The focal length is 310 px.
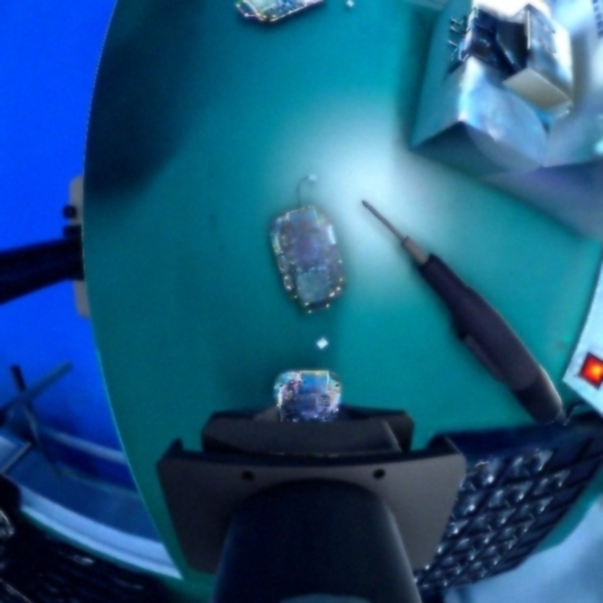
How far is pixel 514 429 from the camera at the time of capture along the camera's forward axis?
0.246 meters

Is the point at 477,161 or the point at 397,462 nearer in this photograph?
the point at 397,462

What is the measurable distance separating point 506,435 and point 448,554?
0.683 feet

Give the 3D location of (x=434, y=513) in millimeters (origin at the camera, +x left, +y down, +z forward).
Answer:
(-47, 75, 84)

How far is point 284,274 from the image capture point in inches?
7.69

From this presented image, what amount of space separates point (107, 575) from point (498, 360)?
0.735 m

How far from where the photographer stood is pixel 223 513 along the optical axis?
8.4 cm

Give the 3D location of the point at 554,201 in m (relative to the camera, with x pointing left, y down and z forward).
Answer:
(-0.169, -0.067, 0.148)

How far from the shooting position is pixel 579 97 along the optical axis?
0.078 m

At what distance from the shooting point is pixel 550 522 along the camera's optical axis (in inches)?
11.29

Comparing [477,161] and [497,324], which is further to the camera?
[497,324]

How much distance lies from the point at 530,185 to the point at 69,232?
0.952 meters

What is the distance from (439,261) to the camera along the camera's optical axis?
185 millimetres

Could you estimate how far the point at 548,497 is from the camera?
0.832ft

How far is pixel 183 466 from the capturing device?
0.268 feet

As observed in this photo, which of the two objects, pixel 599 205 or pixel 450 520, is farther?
pixel 450 520

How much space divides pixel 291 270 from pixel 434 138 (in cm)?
11.9

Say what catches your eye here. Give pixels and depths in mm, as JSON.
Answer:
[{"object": "black electric screwdriver", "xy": [500, 351], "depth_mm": 191}]
